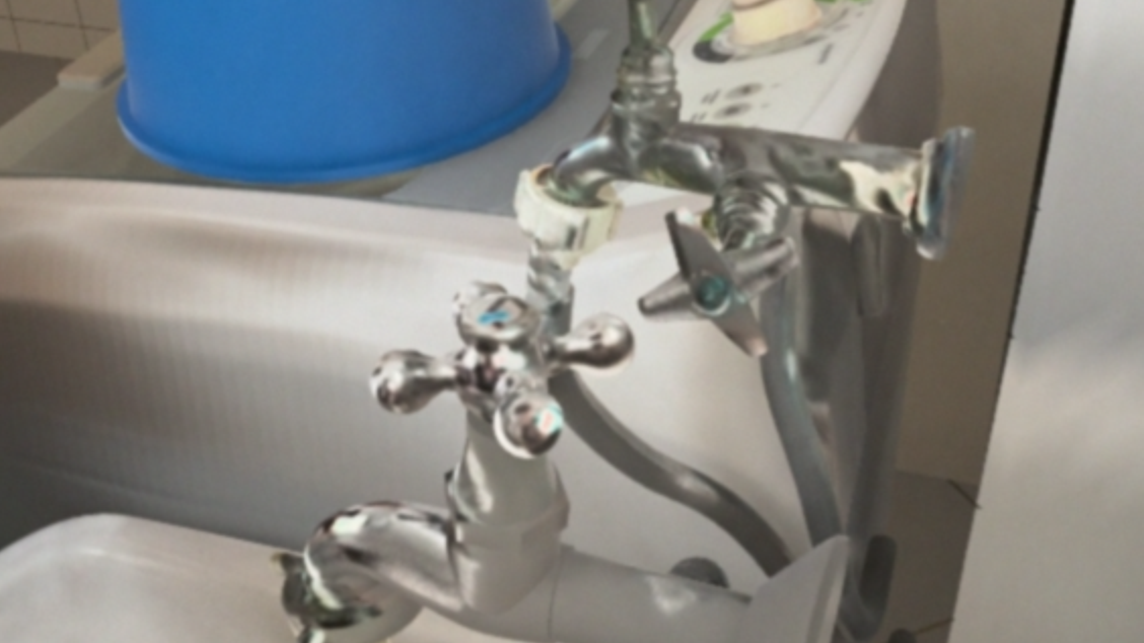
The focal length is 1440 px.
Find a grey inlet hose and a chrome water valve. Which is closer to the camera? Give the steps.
Grey inlet hose: at (570, 386), depth ≈ 56.6 cm
Chrome water valve: at (877, 187), depth ≈ 44.5 cm
Comparison: 44.5 < 56.6
Closer: chrome water valve
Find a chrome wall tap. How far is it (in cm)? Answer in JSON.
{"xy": [378, 558], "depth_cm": 31.8}
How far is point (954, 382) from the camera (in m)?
1.935
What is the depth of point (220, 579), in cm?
75.6
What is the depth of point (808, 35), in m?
0.861
